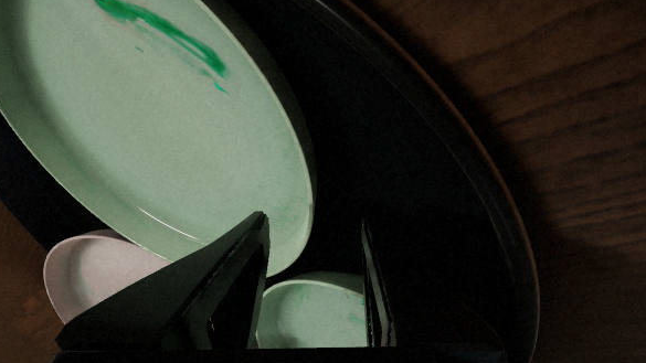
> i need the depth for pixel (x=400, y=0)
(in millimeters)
132 mm.
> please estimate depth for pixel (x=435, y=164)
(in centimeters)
16.1 cm.
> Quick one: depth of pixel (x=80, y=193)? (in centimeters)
26.4 cm.
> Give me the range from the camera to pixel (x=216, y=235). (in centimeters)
26.0 cm.
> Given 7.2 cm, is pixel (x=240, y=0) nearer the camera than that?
No.
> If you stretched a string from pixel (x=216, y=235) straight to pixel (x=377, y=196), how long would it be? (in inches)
4.6 in.
